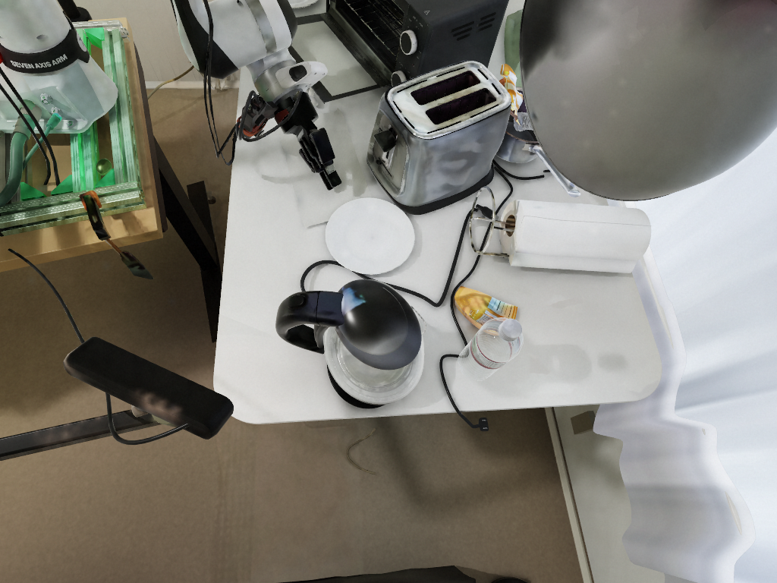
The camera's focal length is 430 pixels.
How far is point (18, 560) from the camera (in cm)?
119.6
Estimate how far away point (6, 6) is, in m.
0.643
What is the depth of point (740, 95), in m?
0.232
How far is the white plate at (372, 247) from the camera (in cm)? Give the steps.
True size ≈ 17.1 cm
Opposite edges: (325, 236), (415, 236)
Apparent size = 415 - 325 = 90 px
Depth = focal length * true size / apparent size = 430 * 17.1 / 90 = 81.7 cm
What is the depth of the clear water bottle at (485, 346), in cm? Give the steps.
True size ≈ 6.0 cm
Opposite edges: (474, 335), (503, 365)
Apparent size = sqrt((503 - 474)^2 + (365 - 335)^2) = 42 px
Depth = focal length * true size / apparent size = 430 * 6.0 / 42 = 61.4 cm
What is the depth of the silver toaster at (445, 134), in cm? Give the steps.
True size ≈ 28.8 cm
Opposite edges: (369, 167), (511, 107)
Apparent size = sqrt((511 - 369)^2 + (167 - 107)^2) = 154 px
Depth = focal length * true size / apparent size = 430 * 28.8 / 154 = 80.4 cm
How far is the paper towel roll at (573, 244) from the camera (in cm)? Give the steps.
True size ≈ 12.1 cm
Opposite edges: (572, 269), (576, 203)
Apparent size = sqrt((576 - 572)^2 + (269 - 203)^2) = 66 px
Depth = focal length * true size / apparent size = 430 * 12.1 / 66 = 78.8 cm
